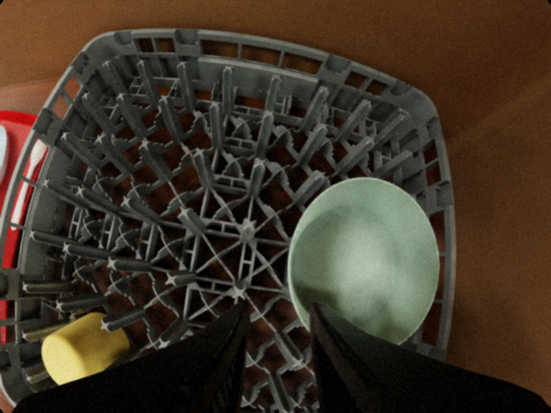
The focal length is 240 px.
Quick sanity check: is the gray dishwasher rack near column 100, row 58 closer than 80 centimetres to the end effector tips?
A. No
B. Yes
B
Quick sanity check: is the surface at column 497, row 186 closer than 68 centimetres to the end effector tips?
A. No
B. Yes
B
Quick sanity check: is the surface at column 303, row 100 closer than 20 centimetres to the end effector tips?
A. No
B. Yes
A
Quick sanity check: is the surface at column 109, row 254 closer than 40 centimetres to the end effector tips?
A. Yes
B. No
A
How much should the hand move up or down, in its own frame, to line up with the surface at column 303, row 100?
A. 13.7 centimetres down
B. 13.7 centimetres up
B
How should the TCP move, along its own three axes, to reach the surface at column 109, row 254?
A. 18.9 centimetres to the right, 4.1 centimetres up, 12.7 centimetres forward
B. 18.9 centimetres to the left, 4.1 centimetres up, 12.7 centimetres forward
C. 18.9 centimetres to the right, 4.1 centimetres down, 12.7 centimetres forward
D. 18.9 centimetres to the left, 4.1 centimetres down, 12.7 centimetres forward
D
